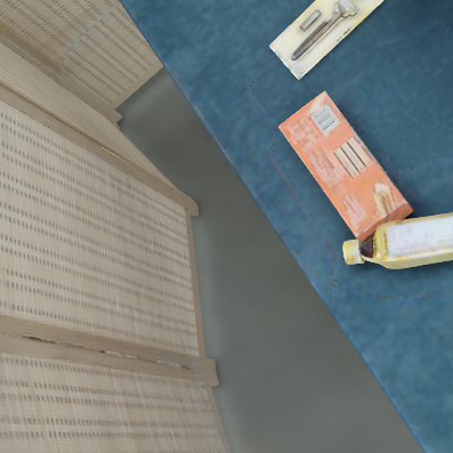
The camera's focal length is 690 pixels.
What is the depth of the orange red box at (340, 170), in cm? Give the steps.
Actual size ≈ 8.7 cm
Edges: (320, 186), (369, 150)
Apparent size = √((369 − 320)² + (186 − 150)²) = 61 px
Distance from the camera = focal length × actual size ÷ apparent size = 690 × 8.7 ÷ 61 = 98.4 cm
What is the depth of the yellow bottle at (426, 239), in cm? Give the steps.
Actual size ≈ 6.5 cm
Edges: (423, 217), (430, 263)
Apparent size = √((430 − 423)² + (263 − 217)²) = 47 px
Distance from the camera = focal length × actual size ÷ apparent size = 690 × 6.5 ÷ 47 = 95.4 cm
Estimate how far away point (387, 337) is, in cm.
97.8
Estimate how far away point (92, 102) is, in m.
2.15
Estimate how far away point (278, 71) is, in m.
1.16
